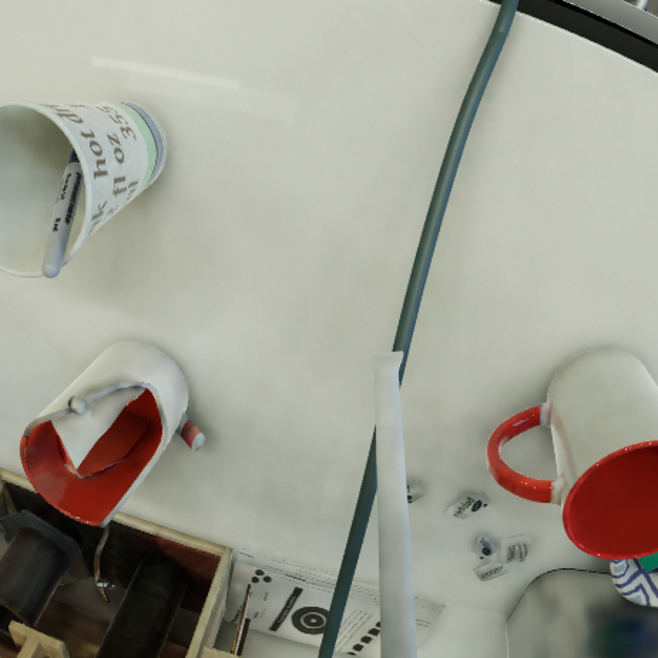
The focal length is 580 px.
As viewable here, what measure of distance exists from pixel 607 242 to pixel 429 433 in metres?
0.182

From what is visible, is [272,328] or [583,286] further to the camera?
[272,328]

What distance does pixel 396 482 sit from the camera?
0.161 m

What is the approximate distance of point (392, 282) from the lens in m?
0.360

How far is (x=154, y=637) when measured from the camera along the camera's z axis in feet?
1.429

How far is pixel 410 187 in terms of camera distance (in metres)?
0.331

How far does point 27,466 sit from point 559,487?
331 millimetres

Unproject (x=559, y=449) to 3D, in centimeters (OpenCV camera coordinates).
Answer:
(13.5, 6.9, 31.4)

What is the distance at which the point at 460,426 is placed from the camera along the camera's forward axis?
0.398 m

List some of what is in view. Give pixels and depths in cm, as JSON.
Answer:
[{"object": "long dark cylinder", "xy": [126, 653], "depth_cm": 40.7}]

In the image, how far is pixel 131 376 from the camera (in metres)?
0.370

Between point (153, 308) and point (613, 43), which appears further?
point (153, 308)

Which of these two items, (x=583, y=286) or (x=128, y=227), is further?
(x=128, y=227)

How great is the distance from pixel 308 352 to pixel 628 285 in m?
0.216

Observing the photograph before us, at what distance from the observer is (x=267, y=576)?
0.500 meters

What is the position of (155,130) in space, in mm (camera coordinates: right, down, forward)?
(-104, -121, 325)

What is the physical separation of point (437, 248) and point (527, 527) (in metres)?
0.246

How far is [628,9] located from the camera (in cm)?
30.0
